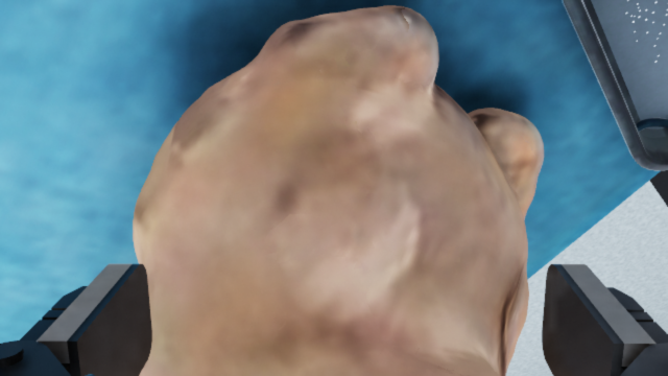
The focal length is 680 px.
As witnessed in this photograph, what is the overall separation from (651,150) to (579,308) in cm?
18.3

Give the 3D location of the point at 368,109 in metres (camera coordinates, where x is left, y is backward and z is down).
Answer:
(-0.010, -0.191, -0.022)

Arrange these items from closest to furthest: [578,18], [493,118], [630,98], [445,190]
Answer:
[445,190] < [578,18] < [493,118] < [630,98]

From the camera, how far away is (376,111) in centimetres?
19.1

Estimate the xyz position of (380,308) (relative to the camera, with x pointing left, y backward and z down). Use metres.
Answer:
(-0.012, -0.174, 0.031)

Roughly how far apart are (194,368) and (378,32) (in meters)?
0.108

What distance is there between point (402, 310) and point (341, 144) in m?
0.047

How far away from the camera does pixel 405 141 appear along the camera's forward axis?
19.0cm

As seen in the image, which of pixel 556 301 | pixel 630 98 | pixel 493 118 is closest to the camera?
pixel 556 301

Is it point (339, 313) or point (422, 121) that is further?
point (422, 121)

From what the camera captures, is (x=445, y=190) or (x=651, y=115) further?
(x=651, y=115)

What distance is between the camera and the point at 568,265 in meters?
0.138

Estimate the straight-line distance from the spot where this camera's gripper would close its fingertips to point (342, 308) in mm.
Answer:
20

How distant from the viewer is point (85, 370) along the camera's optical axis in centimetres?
11.2

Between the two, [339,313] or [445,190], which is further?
[445,190]

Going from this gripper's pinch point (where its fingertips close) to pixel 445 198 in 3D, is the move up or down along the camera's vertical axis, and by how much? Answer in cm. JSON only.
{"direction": "up", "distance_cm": 2.1}

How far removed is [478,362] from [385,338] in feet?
0.089

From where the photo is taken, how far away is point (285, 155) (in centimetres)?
17.9

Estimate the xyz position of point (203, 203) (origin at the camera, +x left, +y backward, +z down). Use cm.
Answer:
(3.5, -18.3, 0.4)

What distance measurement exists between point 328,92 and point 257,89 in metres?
0.021

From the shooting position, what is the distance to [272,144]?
0.593ft

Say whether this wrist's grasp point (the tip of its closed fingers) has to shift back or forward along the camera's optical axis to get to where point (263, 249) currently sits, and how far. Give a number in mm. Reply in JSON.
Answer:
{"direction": "forward", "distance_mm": 22}

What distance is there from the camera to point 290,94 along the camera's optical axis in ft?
0.618

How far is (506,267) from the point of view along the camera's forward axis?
0.208 meters

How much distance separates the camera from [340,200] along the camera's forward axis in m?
0.177

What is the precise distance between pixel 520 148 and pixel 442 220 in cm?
6.8

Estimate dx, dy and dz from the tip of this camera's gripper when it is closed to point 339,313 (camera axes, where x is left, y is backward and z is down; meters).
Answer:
(0.001, -0.019, 0.008)
